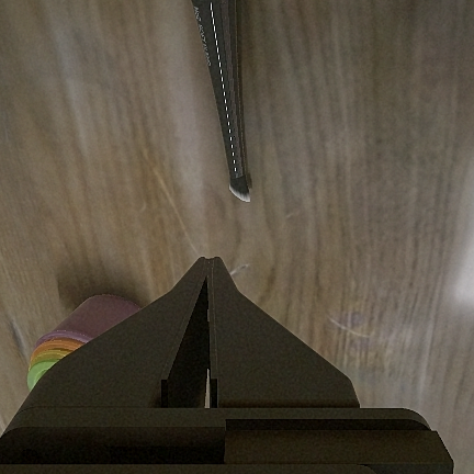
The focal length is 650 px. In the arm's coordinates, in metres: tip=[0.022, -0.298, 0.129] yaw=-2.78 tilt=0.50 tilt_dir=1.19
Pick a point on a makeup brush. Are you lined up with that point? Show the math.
Makeup brush: at (207, 19)
Where the gripper would land: (313, 120)
Gap right in the image ≈ -0.036 m
Gap up in the image ≈ 0.040 m
Image right, in the arm's axes = (cos(yaw), sin(yaw)) = (cos(-2.78), sin(-2.78)) = (-0.935, -0.354)
Image up, in the arm's axes = (-sin(yaw), cos(yaw)) = (0.354, -0.935)
Move = gap right · image right + gap up · image up = -0.036 · (-0.935, -0.354) + 0.040 · (0.354, -0.935) = (0.048, -0.025) m
New position = tip + move = (0.022, -0.298) + (0.048, -0.025) = (0.070, -0.323) m
Distance to move = √(0.048² + (-0.025)²) = 0.054 m
Lined up (within 0.02 m)? 0.054 ≥ 0.02, so no
